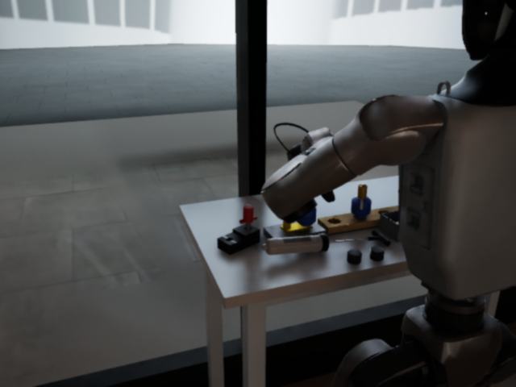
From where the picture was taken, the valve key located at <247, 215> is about 41 in away.
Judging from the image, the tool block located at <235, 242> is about 4 in long.
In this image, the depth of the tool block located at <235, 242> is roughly 40 in.
